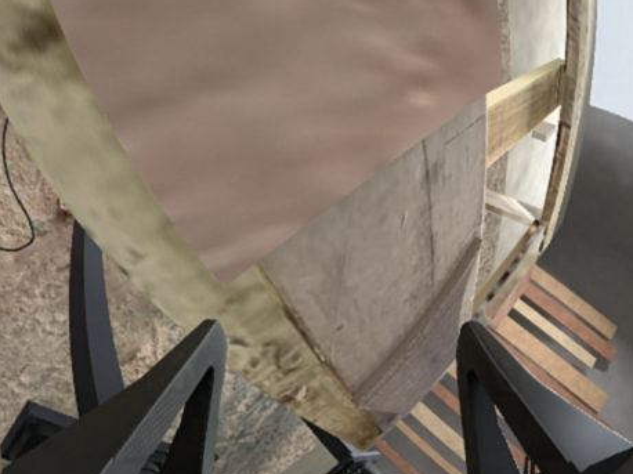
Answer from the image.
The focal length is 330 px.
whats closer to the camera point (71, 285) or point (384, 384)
It looks like point (384, 384) is nearer.
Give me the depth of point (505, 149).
Roughly 0.314 m.
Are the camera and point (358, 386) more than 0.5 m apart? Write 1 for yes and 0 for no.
0
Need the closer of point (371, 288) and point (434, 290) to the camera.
Going with point (371, 288).
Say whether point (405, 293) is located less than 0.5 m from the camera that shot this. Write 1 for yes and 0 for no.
1
